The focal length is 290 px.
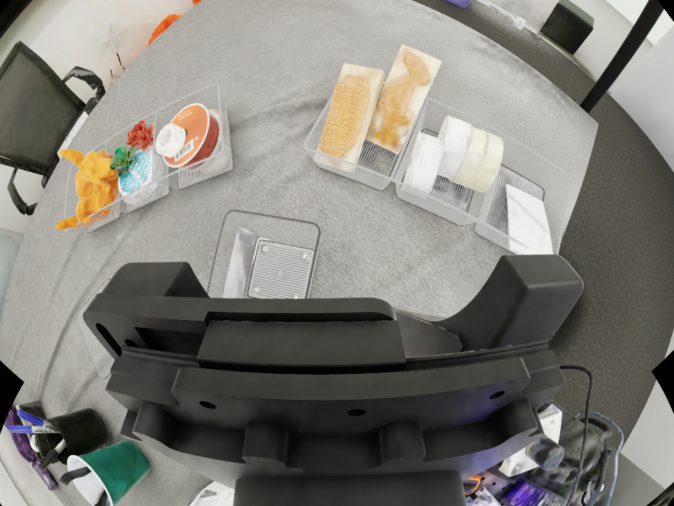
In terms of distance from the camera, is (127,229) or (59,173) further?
(59,173)

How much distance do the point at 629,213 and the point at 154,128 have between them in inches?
81.87

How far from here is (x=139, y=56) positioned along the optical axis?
1.470 ft

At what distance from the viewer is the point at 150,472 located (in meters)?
0.305

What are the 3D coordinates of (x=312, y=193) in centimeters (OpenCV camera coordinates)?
(-3.1, -7.6, 35.7)

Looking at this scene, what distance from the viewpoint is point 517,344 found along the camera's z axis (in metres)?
0.041

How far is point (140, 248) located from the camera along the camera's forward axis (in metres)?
0.364

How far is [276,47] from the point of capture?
1.342ft

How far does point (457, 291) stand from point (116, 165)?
507 mm

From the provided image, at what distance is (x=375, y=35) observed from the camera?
1.315 feet

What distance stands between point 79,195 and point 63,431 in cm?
38.3

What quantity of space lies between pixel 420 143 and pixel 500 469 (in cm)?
41.9

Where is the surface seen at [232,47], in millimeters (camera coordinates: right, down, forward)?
(-197, -390, 418)

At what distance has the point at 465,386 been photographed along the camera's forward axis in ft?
0.098

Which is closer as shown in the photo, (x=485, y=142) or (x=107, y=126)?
(x=485, y=142)

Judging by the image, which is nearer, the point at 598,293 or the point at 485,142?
the point at 485,142

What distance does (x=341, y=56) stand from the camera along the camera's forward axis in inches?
15.54
